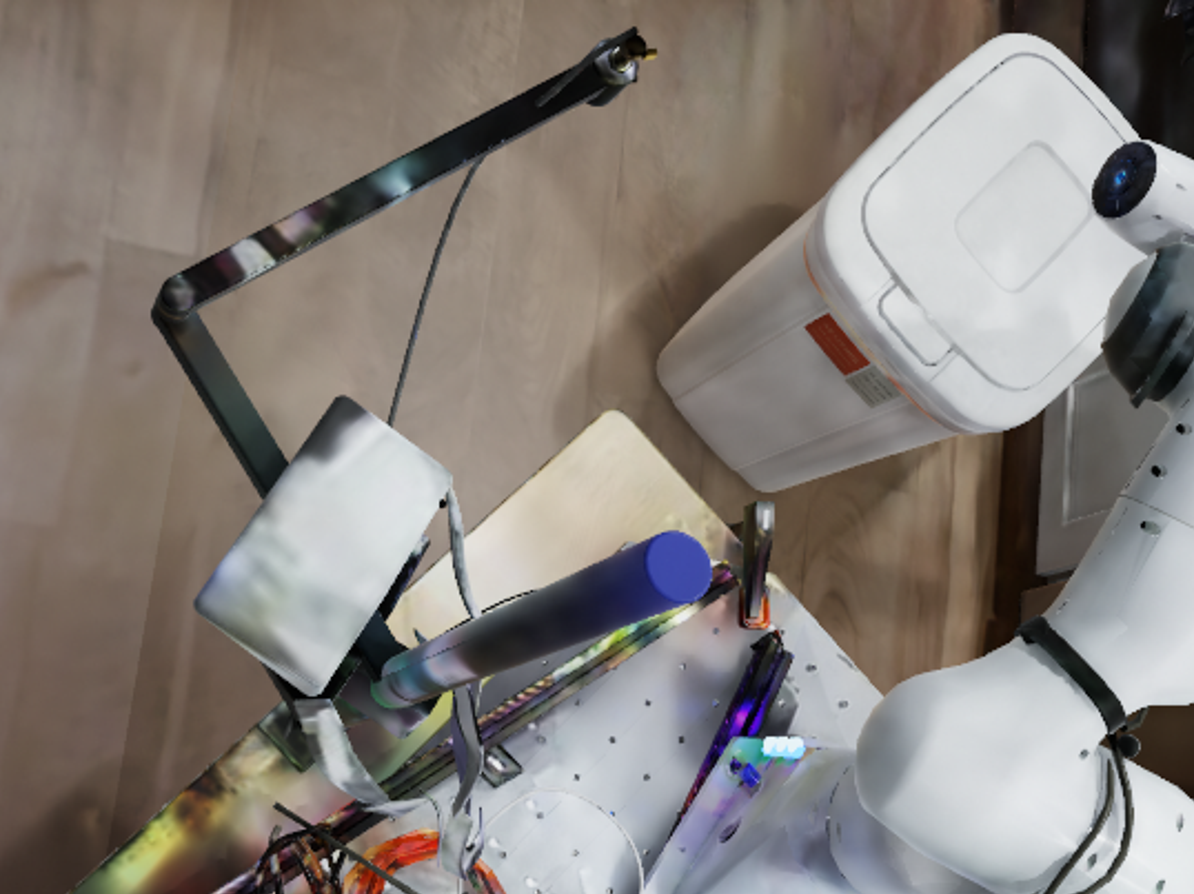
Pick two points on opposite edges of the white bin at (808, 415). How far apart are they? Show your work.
True size ≈ 26.8 cm
Edge pixels: (733, 275), (845, 470)
Apparent size = √((845 − 733)² + (470 − 275)²) = 225 px
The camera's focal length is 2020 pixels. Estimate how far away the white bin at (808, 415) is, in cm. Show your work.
Depth = focal length × true size / apparent size = 2020 × 26.8 / 225 = 240.6 cm
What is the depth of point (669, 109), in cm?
261.1
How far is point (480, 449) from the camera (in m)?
2.43
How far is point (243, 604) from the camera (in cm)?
115.7
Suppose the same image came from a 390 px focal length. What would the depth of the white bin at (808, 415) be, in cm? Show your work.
Depth = focal length × true size / apparent size = 390 × 26.8 / 225 = 46.5 cm
